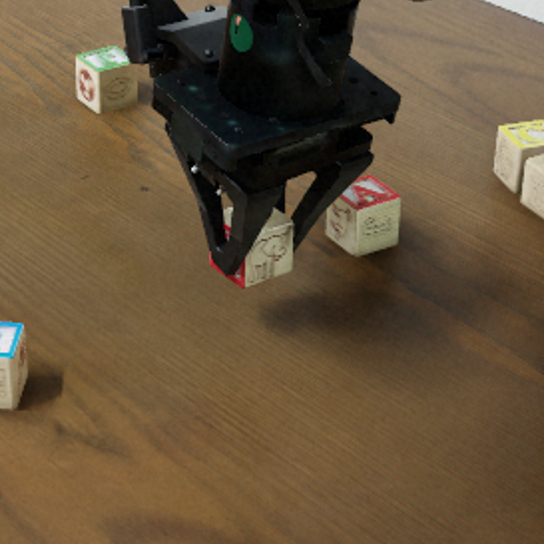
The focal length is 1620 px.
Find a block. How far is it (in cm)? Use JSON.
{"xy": [110, 64], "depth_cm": 103.1}
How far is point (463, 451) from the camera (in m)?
0.740
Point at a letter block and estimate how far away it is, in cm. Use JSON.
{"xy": [371, 200], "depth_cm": 88.1}
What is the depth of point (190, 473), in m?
0.728
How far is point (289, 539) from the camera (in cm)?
69.0
